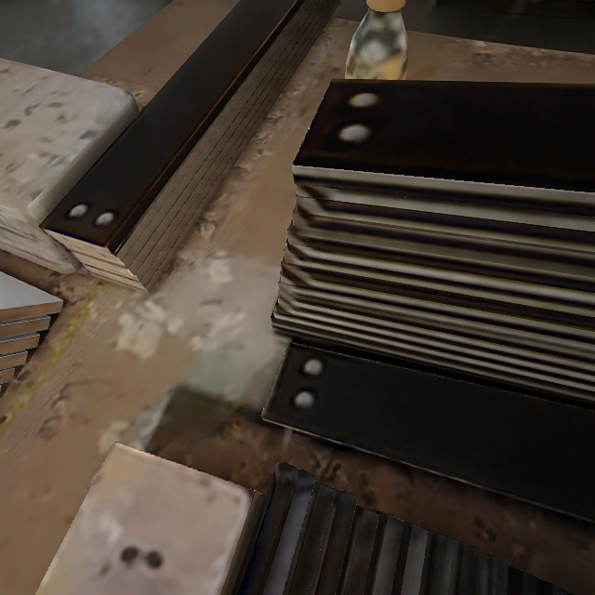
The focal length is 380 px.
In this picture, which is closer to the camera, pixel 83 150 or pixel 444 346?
pixel 444 346

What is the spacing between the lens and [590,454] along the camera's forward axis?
26.7 cm

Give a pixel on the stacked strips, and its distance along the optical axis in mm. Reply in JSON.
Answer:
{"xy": [159, 258], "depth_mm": 409}

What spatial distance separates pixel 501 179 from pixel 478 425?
0.200 meters

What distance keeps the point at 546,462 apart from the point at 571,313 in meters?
0.119

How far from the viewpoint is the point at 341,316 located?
12.10 inches

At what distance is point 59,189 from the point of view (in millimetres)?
377

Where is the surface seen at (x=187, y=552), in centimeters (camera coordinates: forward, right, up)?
(22.4, -6.5, -15.1)

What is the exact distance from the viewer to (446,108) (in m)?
0.197

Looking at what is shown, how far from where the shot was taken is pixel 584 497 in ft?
0.834

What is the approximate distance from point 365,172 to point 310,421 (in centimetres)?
20.8

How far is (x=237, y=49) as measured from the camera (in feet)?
1.623

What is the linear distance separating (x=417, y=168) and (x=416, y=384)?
0.641 feet

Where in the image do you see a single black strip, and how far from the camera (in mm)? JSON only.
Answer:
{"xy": [417, 403], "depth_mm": 305}

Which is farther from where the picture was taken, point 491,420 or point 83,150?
point 83,150

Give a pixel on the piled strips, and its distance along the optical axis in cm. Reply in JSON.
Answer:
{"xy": [365, 227], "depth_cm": 21.5}

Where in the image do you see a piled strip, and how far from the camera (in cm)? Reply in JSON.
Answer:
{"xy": [478, 151], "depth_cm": 17.6}

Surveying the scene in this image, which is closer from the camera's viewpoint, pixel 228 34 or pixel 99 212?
pixel 99 212

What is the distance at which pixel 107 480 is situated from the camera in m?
0.251

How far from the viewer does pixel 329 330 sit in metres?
0.332

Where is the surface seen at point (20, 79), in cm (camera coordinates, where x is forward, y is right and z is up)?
(45.7, -33.3, 26.3)
